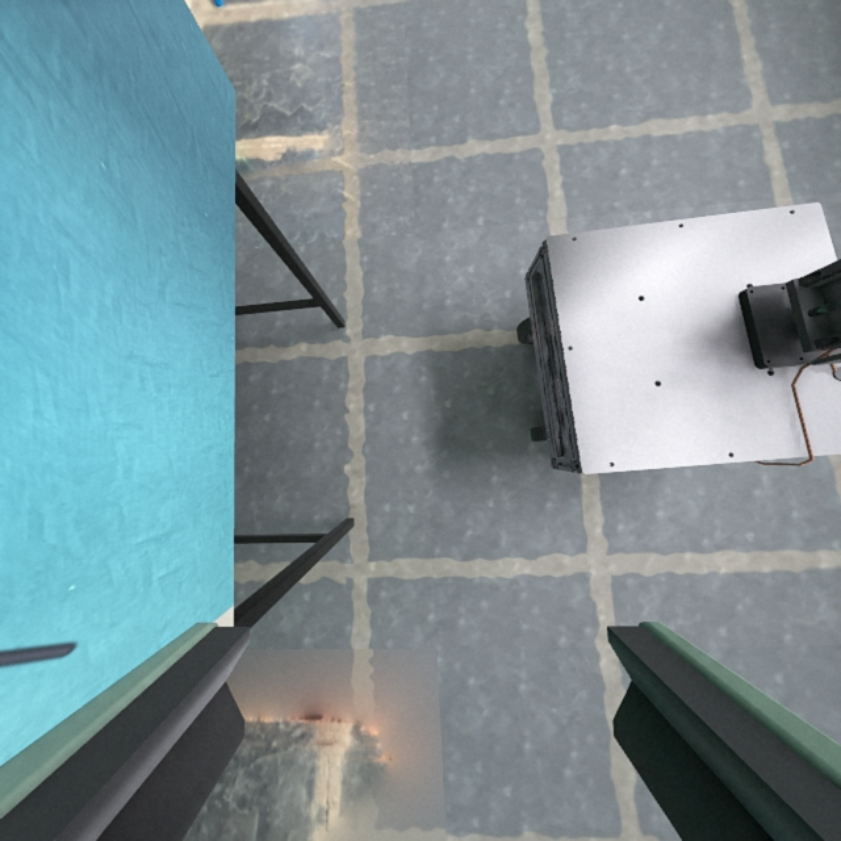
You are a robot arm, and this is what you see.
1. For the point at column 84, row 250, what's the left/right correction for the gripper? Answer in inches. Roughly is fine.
10 left
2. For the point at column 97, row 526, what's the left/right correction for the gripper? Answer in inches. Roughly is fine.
10 left
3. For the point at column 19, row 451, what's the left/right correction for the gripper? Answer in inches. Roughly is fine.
10 left
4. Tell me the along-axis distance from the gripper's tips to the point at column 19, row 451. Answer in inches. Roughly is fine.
3
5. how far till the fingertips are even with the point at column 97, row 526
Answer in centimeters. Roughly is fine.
12
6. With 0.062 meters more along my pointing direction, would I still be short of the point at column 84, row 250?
Yes
